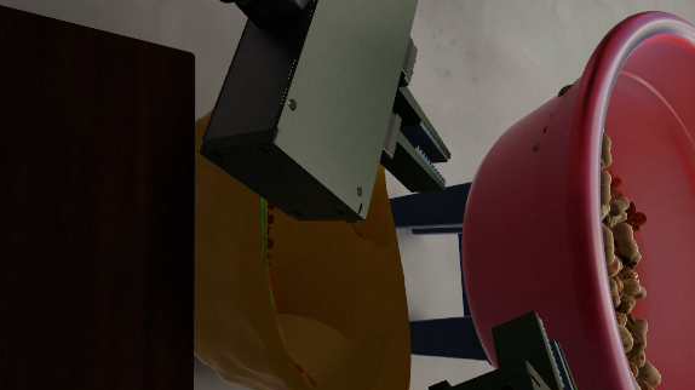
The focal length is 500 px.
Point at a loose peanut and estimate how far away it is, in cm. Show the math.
Location: (642, 328)
Endpoints: (639, 318), (639, 350)
Span in pixels = 350 - 318 = 32 px
True span ~ 2.6 cm
Depth = focal length * true span / span in pixels = 500 * 2.6 / 32 = 40.6 cm
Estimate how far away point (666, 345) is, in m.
0.539
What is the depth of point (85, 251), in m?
0.352
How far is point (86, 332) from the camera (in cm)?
34.5
